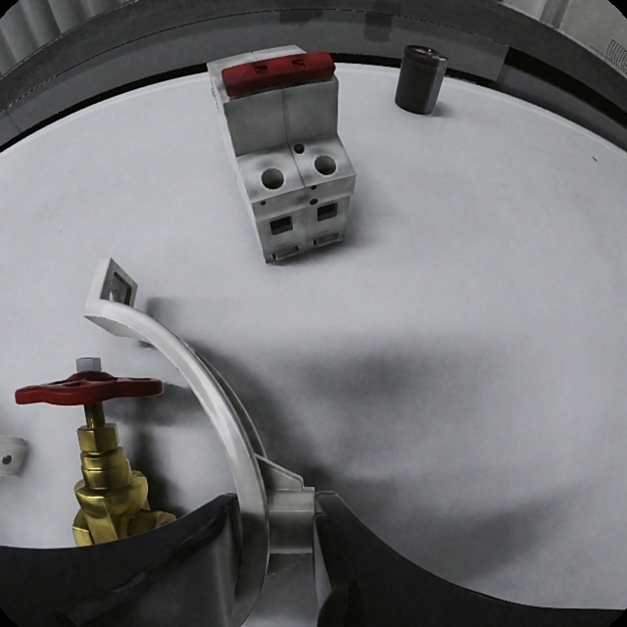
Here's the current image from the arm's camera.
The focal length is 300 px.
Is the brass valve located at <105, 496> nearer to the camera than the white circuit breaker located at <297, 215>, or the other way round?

the brass valve

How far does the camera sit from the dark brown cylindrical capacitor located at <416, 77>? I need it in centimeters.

about 13.7 centimeters

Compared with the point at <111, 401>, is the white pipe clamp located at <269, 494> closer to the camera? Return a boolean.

true

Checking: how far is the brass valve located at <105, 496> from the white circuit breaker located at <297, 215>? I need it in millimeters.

about 107 millimeters

